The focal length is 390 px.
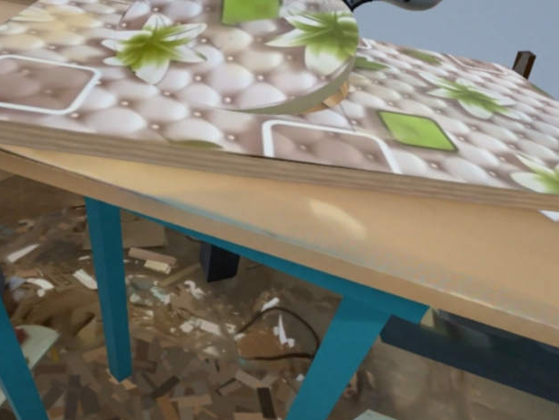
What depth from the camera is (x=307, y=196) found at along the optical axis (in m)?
0.30

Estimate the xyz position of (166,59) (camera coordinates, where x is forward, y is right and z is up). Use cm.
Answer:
(37.2, -10.7, 14.3)

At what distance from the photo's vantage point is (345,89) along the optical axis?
453 millimetres

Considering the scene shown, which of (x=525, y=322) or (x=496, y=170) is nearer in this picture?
(x=525, y=322)

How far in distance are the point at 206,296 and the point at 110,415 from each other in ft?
1.68

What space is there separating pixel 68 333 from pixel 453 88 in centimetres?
114.0

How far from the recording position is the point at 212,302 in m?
1.40

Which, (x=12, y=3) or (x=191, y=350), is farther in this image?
(x=191, y=350)

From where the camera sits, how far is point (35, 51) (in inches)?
13.71

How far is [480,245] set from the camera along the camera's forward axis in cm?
29.5

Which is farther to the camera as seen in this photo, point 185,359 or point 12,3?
point 185,359

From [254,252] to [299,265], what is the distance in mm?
38

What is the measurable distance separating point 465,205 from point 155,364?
3.431 ft

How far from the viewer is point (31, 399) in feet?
2.39

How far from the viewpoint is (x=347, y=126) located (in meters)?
0.36

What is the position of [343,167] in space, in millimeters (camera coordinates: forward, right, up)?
(300, 49, 32)

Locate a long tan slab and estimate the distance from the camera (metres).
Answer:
(526,266), 0.287 metres

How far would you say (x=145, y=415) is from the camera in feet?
3.25
